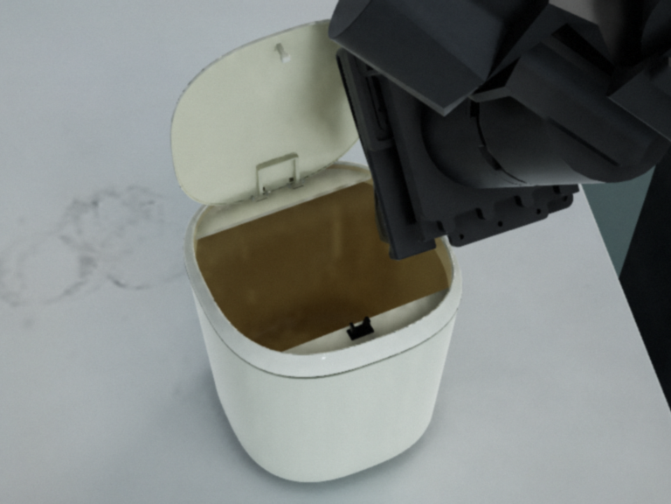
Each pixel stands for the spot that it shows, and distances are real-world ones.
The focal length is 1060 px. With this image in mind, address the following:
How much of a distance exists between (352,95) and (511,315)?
279 mm

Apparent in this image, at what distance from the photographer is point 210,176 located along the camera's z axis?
0.563m

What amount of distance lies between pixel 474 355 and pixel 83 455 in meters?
0.254

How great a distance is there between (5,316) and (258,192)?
22.7 cm

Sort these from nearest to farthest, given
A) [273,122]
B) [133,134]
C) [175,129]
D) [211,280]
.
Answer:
1. [175,129]
2. [273,122]
3. [211,280]
4. [133,134]

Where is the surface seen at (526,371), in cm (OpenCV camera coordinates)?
(12.2, 7.6, 67.9)

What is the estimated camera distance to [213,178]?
1.859 ft

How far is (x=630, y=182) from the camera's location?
5.829 feet

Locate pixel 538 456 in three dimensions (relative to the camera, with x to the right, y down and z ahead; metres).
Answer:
(0.122, 0.122, 0.640)

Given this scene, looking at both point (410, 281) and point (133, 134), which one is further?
point (133, 134)

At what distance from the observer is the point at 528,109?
0.371 metres

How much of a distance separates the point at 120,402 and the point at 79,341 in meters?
0.057

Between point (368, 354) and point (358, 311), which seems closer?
point (368, 354)

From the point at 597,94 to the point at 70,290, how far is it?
45.5 centimetres

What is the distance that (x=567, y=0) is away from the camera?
0.339m

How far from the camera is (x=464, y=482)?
0.629 meters

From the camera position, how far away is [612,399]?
66.6 cm

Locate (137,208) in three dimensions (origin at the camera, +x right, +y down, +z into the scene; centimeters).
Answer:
(-14.5, -3.2, 76.9)

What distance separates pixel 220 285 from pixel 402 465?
0.153m

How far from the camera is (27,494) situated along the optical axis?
24.49 inches

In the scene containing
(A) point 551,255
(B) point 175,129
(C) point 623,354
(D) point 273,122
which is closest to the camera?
(B) point 175,129

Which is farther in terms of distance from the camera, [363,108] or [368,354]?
[368,354]

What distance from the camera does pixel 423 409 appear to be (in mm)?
603
